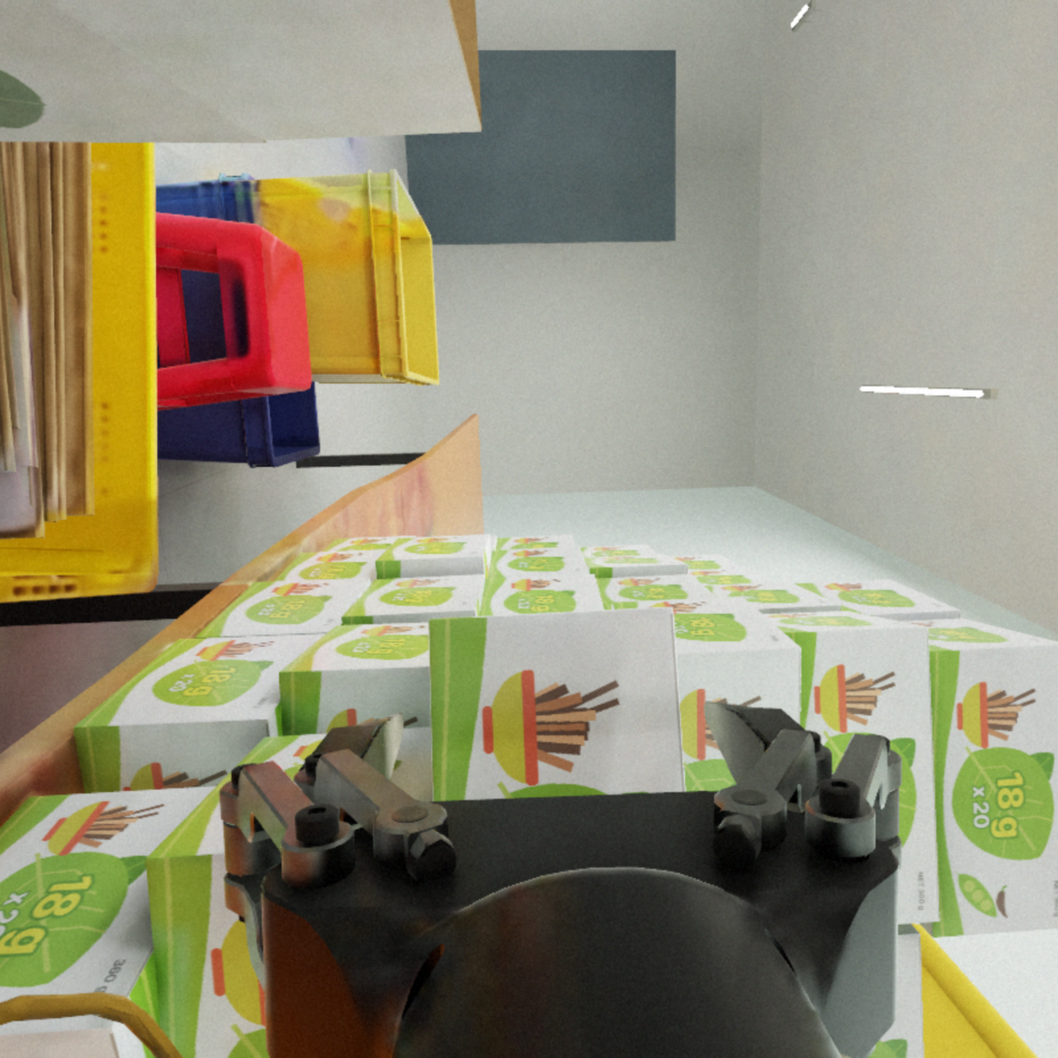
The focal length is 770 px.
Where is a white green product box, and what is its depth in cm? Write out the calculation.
Position in the image: (1013, 672)
Edges: (985, 624), (1001, 932)
Size in pixels = √((1001 − 985)² + (932 − 624)²) = 308 px
Real size ≈ 14.9 cm
Distance = focal length × real size ÷ size in pixels = 770 × 14.9 ÷ 308 = 37.2 cm
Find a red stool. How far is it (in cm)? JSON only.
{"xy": [266, 307], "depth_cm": 120.6}
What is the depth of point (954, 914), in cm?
37.2
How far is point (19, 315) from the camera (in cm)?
42.3
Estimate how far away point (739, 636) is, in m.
0.346
